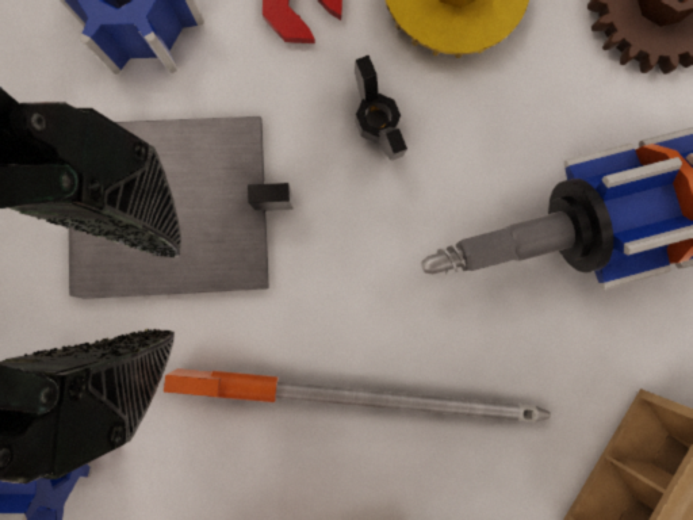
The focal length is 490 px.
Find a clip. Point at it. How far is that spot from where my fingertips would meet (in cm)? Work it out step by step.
Where the fingertips would meet: at (163, 292), depth ≈ 19.5 cm
Clip: at (275, 16), depth ≈ 28.9 cm
Forward = object depth - fingertip depth = 28.9 - 19.5 = 9.4 cm
Right of the fingertips ≈ 3.1 cm
Down from the fingertips ≈ -15.6 cm
Straight-line distance = √(forward² + right² + down²) = √(9.4² + 3.1² + (-15.6)²) = 18.5 cm
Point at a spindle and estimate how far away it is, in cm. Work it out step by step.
Pixel: (270, 389)
Edge pixels: (165, 379), (550, 415)
Size in the image = √((550 - 165)² + (415 - 379)²) = 387 px
Physical size ≈ 21.1 cm
Distance = focal length × physical size / size in the image = 490 × 21.1 / 387 = 26.7 cm
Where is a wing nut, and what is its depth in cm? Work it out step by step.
Pixel: (370, 87)
Edge pixels: (354, 64), (395, 159)
Size in the image = √((395 - 354)² + (159 - 64)²) = 103 px
Physical size ≈ 5.8 cm
Distance = focal length × physical size / size in the image = 490 × 5.8 / 103 = 27.6 cm
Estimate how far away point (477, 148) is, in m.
0.293
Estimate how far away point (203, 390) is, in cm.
25.6
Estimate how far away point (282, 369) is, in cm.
28.1
